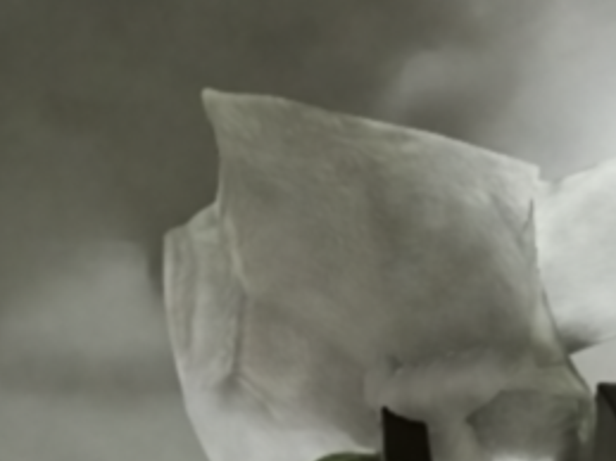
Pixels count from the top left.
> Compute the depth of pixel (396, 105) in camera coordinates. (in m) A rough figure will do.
Maybe 0.26 m.
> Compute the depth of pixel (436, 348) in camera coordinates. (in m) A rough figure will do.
Maybe 0.15 m.
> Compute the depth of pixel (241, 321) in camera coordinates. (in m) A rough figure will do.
Maybe 0.19 m.
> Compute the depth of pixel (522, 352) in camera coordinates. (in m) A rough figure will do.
Maybe 0.14 m.
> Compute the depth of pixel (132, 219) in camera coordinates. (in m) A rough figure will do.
Maybe 0.28 m.
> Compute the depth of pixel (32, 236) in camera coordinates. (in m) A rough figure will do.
Maybe 0.28 m.
